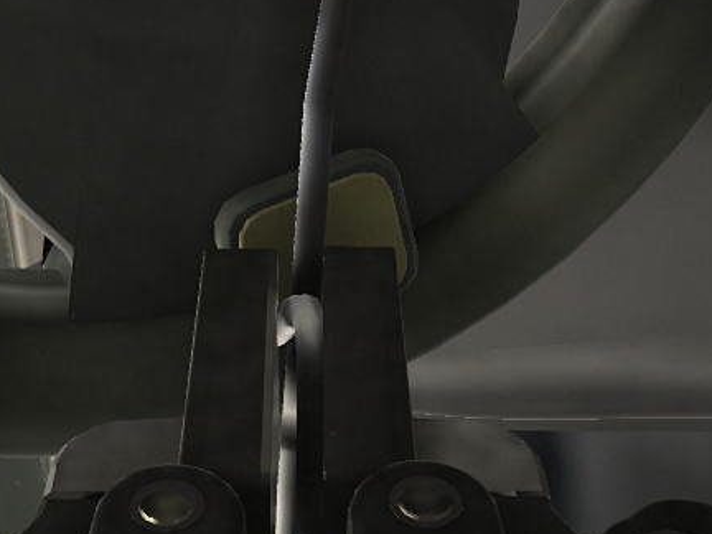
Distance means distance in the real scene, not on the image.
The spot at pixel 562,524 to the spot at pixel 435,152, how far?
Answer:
Approx. 2.8 in.
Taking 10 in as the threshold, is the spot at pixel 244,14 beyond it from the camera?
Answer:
No.
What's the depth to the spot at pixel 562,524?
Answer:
Approx. 4.3 in.
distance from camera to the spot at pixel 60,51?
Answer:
Approx. 5.8 in.
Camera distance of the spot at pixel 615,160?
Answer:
Approx. 7.0 in.
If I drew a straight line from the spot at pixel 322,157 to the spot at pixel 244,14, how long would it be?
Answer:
Approx. 0.9 in.
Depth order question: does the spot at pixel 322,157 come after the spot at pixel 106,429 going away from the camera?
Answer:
Yes.
